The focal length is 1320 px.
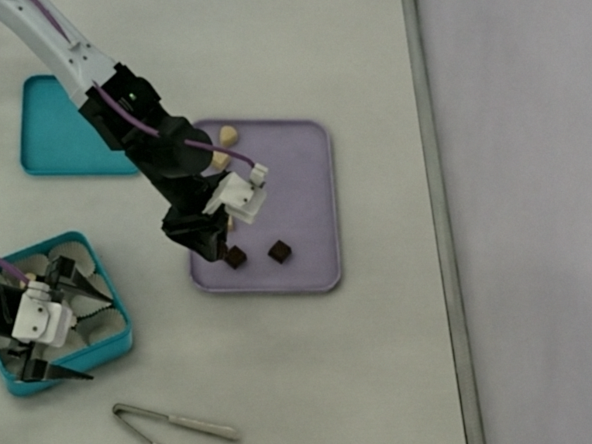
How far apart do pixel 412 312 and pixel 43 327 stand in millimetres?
696

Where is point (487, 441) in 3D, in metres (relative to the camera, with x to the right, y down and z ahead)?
(0.266, 0.306, 1.825)

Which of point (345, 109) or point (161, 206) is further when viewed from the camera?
point (345, 109)

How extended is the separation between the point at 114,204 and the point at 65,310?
60.7 centimetres

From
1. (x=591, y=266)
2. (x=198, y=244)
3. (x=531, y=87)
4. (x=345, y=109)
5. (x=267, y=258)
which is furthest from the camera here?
(x=345, y=109)

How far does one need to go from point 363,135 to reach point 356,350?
378mm

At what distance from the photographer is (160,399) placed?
1797mm

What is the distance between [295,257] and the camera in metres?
1.933

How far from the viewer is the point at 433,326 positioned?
1.894m

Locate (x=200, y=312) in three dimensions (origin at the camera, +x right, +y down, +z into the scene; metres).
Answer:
(-0.136, 0.129, 1.874)

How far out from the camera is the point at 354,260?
1.942 metres

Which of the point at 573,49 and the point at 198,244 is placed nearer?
the point at 573,49

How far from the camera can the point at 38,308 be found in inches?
53.44

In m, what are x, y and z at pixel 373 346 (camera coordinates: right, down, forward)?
(0.109, 0.177, 1.868)

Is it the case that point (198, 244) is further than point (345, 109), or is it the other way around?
point (345, 109)

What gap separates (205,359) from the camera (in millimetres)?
1835

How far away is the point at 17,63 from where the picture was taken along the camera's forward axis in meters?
2.084

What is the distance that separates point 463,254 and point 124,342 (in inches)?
20.28

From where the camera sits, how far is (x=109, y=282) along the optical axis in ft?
5.972

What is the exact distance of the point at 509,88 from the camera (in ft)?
5.527

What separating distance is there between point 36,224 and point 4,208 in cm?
5.5

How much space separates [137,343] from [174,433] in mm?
146

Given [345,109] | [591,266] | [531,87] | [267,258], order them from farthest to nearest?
1. [345,109]
2. [267,258]
3. [531,87]
4. [591,266]
